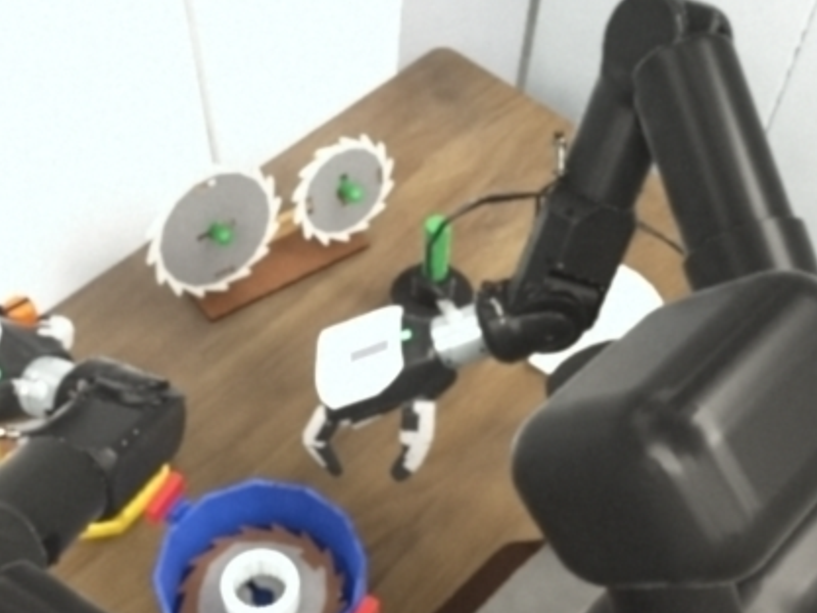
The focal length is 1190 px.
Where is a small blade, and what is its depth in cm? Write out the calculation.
Pixel: (345, 161)
Edges: (307, 236), (374, 148)
Size in the image = sqrt((374 - 307)**2 + (236 - 148)**2) = 111 px
Physical size ~ 12.1 cm
Distance = focal length * physical size / size in the image = 1190 * 12.1 / 111 = 129.7 cm
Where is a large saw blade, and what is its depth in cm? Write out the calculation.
Pixel: (187, 271)
Edges: (168, 281), (258, 172)
Size in the image = sqrt((258 - 168)**2 + (281 - 172)**2) = 141 px
Physical size ~ 14.6 cm
Distance = focal length * physical size / size in the image = 1190 * 14.6 / 141 = 123.2 cm
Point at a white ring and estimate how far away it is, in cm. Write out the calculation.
Pixel: (267, 563)
Edges: (223, 595), (297, 587)
Size in the image = sqrt((297 - 223)**2 + (595 - 587)**2) = 74 px
Physical size ~ 6.7 cm
Distance = focal length * physical size / size in the image = 1190 * 6.7 / 74 = 107.7 cm
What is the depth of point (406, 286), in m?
1.312
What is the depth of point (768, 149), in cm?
83.1
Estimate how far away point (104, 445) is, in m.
0.760
